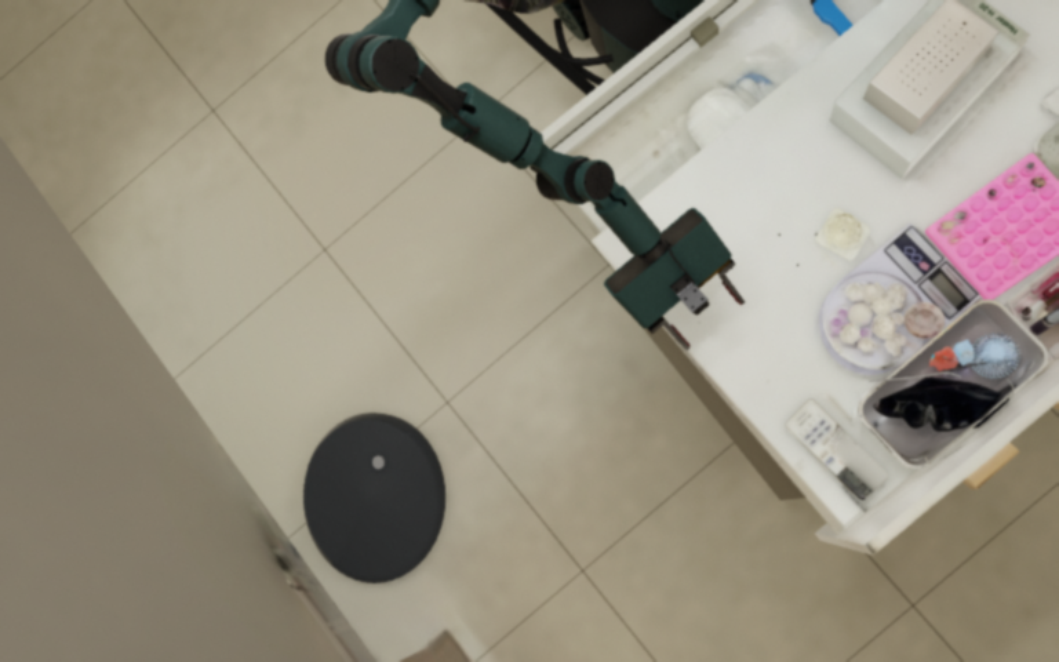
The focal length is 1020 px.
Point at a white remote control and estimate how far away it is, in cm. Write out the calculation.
Pixel: (844, 466)
Opposite edges: (797, 410), (875, 489)
Size in the image = √((875 − 797)² + (489 − 410)²) = 111 px
Real size ≈ 15.1 cm
Distance = focal length × real size / size in the image = 1020 × 15.1 / 111 = 138.8 cm
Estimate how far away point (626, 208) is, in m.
1.25
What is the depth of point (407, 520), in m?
2.27
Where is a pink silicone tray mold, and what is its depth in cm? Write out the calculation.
Pixel: (1027, 213)
Opposite edges: (979, 190), (1036, 268)
Size in the image = √((1036 − 979)² + (268 − 190)²) = 97 px
Real size ≈ 13.7 cm
Distance = focal length × real size / size in the image = 1020 × 13.7 / 97 = 144.1 cm
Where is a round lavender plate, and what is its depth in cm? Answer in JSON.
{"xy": [830, 311], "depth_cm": 145.8}
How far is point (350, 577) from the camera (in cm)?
228.5
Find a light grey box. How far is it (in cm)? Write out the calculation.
Pixel: (959, 69)
Opposite edges: (861, 147), (992, 6)
Size in the image = √((992 − 861)² + (147 − 6)²) = 192 px
Real size ≈ 26.3 cm
Distance = focal length × real size / size in the image = 1020 × 26.3 / 192 = 139.7 cm
